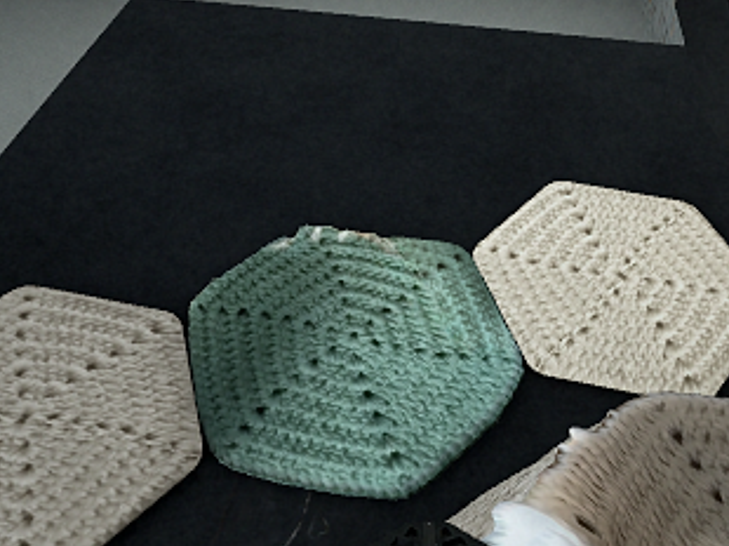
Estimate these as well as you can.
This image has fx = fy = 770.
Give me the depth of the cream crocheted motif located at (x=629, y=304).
Approximately 41.6 cm.
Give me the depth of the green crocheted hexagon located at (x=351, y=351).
Approximately 39.4 cm.
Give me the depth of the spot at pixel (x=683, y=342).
Approximately 39.9 cm.
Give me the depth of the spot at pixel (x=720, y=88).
Approximately 12.6 cm.
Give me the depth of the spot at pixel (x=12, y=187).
Approximately 48.1 cm.
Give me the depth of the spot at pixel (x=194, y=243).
Approximately 45.1 cm.
